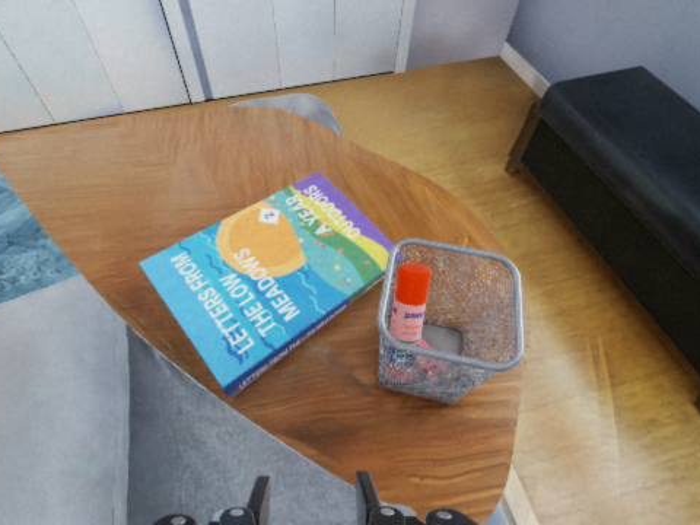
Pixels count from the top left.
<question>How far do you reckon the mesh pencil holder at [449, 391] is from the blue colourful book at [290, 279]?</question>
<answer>approx 17.9 centimetres</answer>
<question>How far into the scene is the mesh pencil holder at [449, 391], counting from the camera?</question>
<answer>Around 36.2 centimetres.</answer>
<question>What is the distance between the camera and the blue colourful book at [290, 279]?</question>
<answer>It's 41.2 centimetres away.</answer>
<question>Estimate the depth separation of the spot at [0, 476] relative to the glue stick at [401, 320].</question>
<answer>20.7 centimetres.</answer>
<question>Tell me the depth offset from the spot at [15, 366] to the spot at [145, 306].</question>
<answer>Around -23.6 centimetres, I think.</answer>
